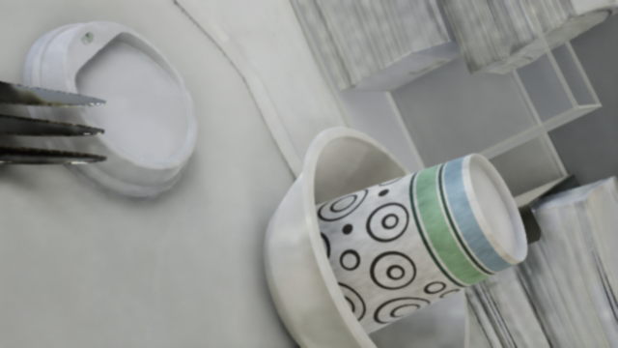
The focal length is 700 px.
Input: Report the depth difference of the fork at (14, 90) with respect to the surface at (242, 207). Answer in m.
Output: -0.104
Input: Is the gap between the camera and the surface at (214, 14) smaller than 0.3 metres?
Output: No
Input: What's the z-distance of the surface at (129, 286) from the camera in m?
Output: 0.301
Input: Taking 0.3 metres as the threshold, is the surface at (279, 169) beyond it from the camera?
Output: Yes
